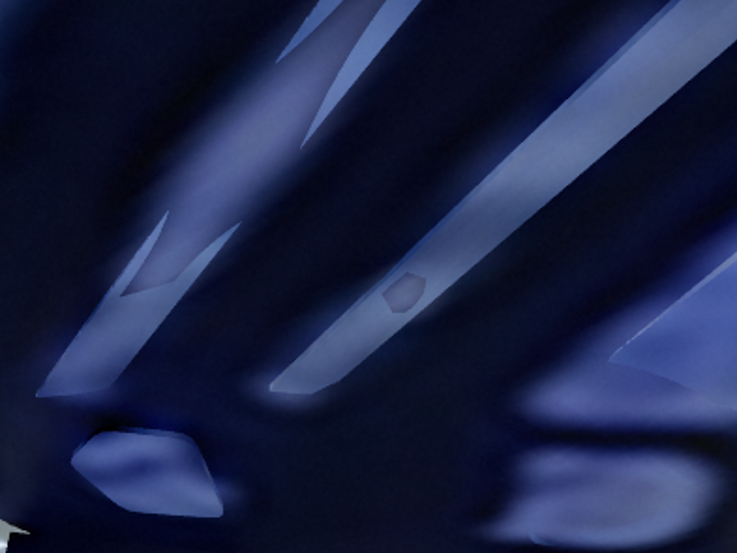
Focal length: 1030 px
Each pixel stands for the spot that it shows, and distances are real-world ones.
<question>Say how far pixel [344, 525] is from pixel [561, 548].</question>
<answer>Looks like 15 mm.</answer>
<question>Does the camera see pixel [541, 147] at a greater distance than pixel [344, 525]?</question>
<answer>no</answer>
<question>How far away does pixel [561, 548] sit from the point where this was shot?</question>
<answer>It's about 71 mm away.</answer>
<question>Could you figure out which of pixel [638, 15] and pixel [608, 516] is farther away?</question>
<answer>Pixel [608, 516] is deeper.</answer>
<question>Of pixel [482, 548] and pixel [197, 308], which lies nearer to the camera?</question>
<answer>Pixel [197, 308].</answer>
